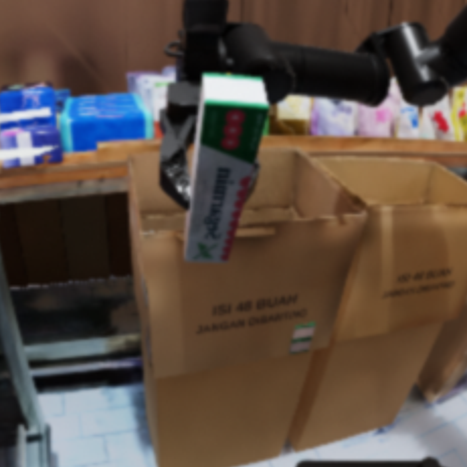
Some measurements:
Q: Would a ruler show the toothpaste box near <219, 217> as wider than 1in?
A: yes
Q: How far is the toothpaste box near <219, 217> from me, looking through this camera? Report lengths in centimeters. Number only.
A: 38.0
